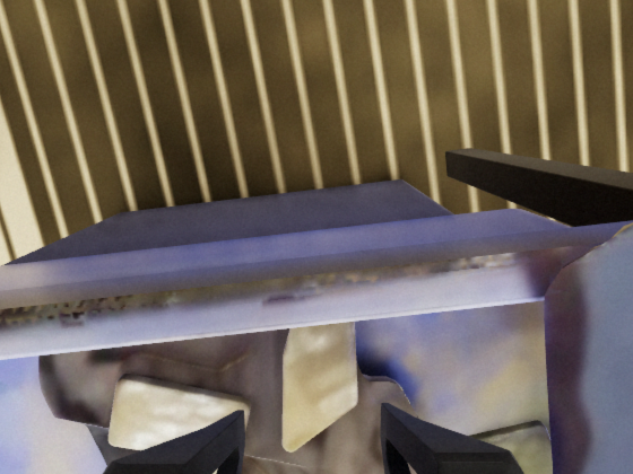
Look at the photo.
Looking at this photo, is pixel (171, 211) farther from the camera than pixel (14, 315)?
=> yes
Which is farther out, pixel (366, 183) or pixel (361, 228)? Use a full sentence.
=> Out of pixel (366, 183) and pixel (361, 228), the one further from the camera is pixel (366, 183).
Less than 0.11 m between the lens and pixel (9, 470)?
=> no
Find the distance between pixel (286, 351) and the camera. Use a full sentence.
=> Relative to the camera, pixel (286, 351) sits at a depth of 0.226 m.
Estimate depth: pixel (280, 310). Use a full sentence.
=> Seen from the camera, pixel (280, 310) lies at a depth of 0.122 m.
